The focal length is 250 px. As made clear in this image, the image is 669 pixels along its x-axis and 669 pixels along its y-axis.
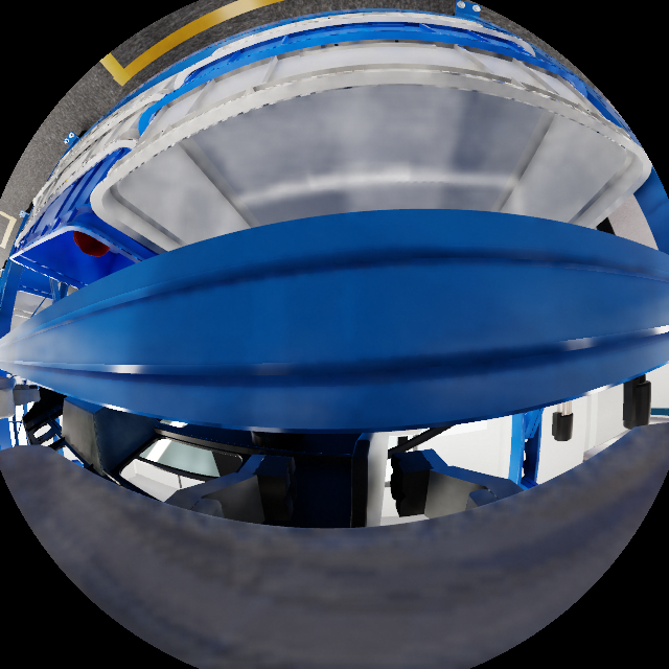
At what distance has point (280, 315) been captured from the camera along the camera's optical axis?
0.199ft

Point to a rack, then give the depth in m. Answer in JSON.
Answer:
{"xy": [369, 348], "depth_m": 0.056}

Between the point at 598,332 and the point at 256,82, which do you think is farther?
the point at 256,82

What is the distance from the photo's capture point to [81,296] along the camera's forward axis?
8.0 cm

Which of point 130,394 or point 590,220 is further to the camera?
point 590,220

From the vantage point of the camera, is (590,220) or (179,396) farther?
(590,220)

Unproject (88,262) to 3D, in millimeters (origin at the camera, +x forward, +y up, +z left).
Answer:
(423, 197, 678)

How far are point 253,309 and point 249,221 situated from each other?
402 millimetres

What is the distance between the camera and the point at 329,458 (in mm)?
111

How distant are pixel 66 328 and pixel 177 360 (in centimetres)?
10.4

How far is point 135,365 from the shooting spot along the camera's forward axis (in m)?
0.07

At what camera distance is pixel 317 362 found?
2.27 inches

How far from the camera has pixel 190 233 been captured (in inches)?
9.83

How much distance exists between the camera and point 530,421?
1.137ft

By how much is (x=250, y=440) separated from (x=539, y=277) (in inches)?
6.36

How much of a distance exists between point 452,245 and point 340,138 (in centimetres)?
27.5

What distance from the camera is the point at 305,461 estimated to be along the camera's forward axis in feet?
0.38

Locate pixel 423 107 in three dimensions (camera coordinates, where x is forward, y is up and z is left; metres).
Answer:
(0.177, 0.248, -0.097)
